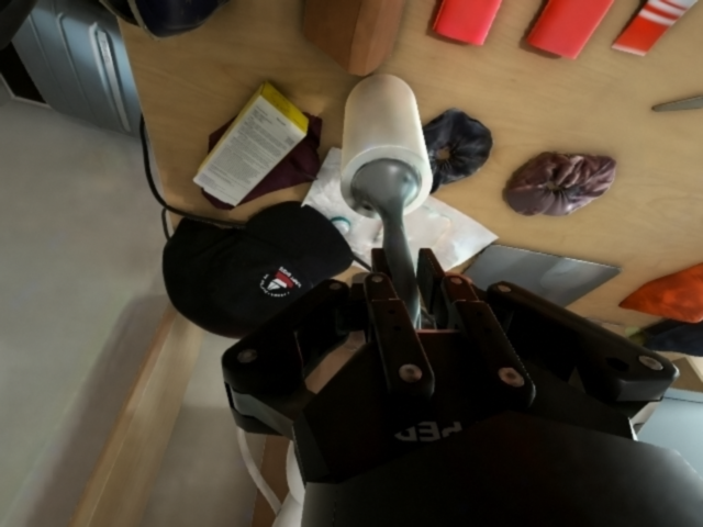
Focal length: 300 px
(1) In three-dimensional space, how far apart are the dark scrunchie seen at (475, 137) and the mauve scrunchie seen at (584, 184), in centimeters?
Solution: 15.2
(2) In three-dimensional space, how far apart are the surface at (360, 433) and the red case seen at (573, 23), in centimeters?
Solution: 31.5
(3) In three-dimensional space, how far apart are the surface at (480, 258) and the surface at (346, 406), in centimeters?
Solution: 44.5
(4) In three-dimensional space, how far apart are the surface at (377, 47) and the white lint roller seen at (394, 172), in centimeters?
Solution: 10.1
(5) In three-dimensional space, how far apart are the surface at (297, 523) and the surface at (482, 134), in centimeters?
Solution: 53.3
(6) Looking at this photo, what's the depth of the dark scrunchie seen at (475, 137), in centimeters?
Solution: 30.8
